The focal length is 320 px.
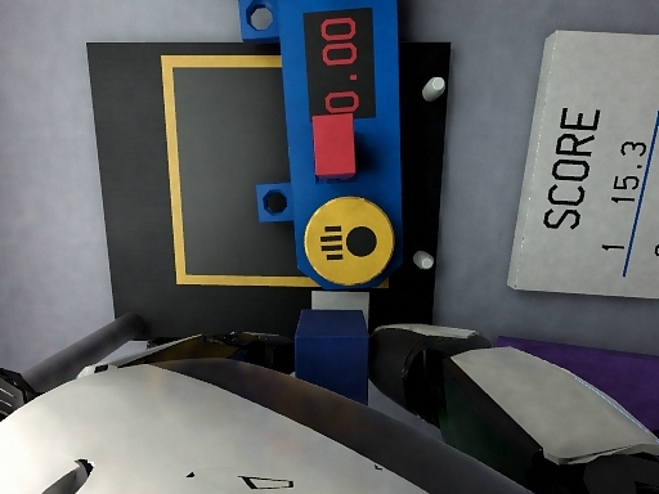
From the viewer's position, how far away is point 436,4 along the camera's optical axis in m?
0.149

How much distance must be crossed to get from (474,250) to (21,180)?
242mm

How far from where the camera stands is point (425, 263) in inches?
5.94

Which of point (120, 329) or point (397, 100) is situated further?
point (120, 329)

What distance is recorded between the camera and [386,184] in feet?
0.452

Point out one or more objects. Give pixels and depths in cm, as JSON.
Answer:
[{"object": "red block", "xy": [337, 131], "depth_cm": 10.9}]

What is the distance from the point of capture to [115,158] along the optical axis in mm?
159

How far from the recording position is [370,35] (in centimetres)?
12.8

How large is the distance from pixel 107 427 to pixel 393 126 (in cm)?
13.2

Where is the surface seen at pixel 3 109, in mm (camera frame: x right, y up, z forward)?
(-167, 70, 162)

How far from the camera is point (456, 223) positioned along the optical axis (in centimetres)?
16.5

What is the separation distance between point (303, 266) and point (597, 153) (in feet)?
0.486

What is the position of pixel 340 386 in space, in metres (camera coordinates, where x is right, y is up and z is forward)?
(0.004, -0.054, 0.122)

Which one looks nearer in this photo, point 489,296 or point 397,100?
point 397,100

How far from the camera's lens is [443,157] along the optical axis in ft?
0.507

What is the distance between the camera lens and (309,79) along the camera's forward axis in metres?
0.132

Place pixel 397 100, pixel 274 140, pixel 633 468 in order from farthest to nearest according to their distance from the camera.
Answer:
pixel 274 140, pixel 397 100, pixel 633 468

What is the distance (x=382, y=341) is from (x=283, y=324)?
0.215 feet
